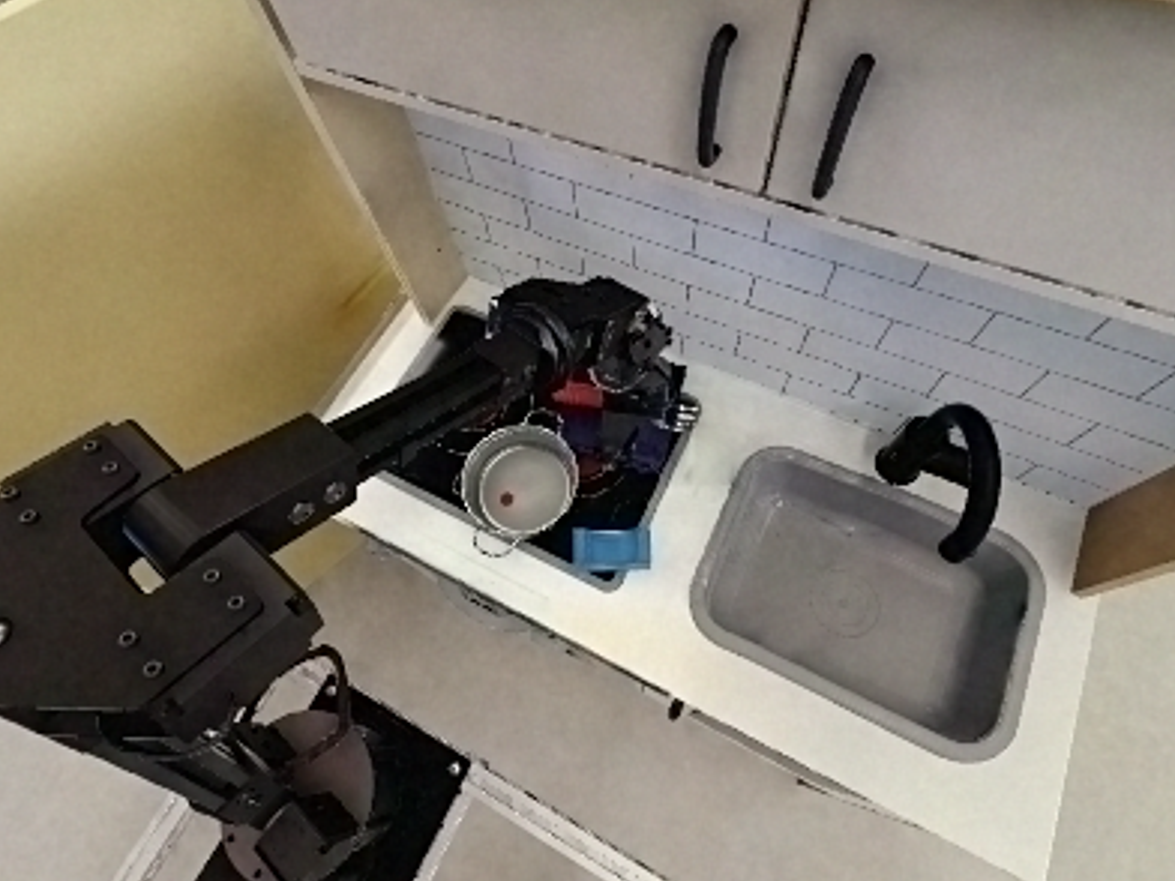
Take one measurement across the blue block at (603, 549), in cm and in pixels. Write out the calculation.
Physical size ≈ 6.1 cm
Edges: (572, 549), (649, 549)
Size in the image = 649 - 572 = 77 px
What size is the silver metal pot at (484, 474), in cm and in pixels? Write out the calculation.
Physical size ≈ 10.0 cm
Edges: (467, 510), (572, 455)
Size in the image = sqrt((572 - 467)^2 + (510 - 455)^2) = 119 px
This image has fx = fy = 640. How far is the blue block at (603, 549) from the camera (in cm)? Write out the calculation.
Distance from the camera = focal length * physical size / size in the image = 640 * 6.1 / 77 = 50.7 cm
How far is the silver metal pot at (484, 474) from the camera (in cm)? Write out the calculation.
Distance from the camera = focal length * physical size / size in the image = 640 * 10.0 / 119 = 53.8 cm
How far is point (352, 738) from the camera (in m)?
0.421
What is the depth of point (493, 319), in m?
0.343
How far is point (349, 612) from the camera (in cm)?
122.6
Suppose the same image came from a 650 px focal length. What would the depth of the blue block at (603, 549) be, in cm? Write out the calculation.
Distance from the camera = focal length * physical size / size in the image = 650 * 6.1 / 77 = 51.5 cm
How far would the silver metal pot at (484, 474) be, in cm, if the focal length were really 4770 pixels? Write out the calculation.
Distance from the camera = focal length * physical size / size in the image = 4770 * 10.0 / 119 = 400.8 cm
